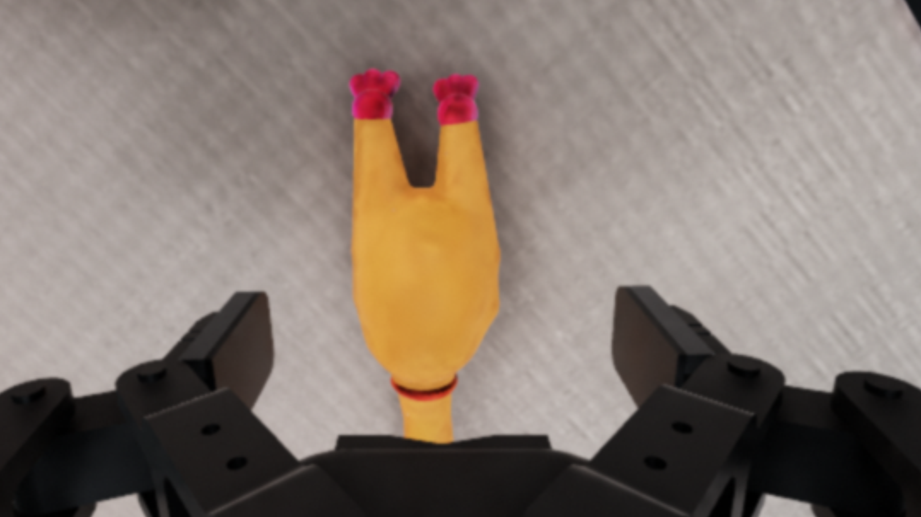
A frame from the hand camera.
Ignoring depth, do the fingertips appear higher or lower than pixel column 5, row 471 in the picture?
higher

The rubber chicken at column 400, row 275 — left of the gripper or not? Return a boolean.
true

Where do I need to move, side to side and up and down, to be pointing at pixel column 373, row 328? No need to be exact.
left by 2 cm, then down by 2 cm

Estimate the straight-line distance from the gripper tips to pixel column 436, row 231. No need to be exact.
3 cm

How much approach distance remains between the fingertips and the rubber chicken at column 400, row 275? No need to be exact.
2 cm

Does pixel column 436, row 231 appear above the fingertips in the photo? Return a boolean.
true

